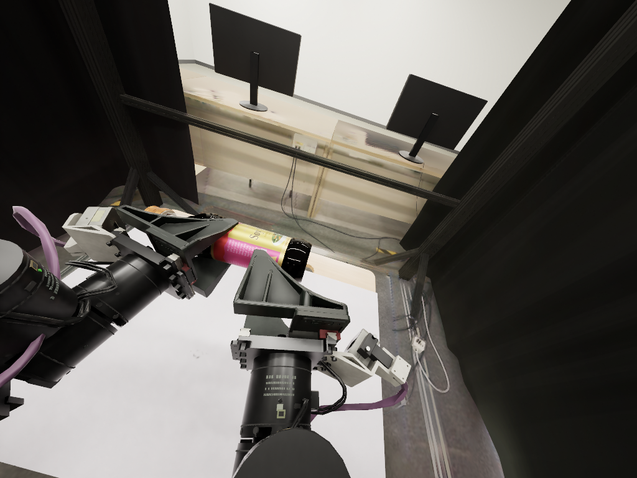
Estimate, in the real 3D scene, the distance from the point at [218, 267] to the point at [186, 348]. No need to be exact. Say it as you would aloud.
twenty-eight centimetres
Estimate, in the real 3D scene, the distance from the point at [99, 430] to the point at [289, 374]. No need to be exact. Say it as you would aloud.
forty-two centimetres
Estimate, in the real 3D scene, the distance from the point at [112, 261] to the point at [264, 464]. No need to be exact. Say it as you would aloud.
thirty centimetres
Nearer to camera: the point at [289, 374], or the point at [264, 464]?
the point at [264, 464]
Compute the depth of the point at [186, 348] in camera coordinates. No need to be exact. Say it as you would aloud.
forty-four centimetres
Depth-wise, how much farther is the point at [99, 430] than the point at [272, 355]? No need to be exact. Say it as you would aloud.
fifteen centimetres
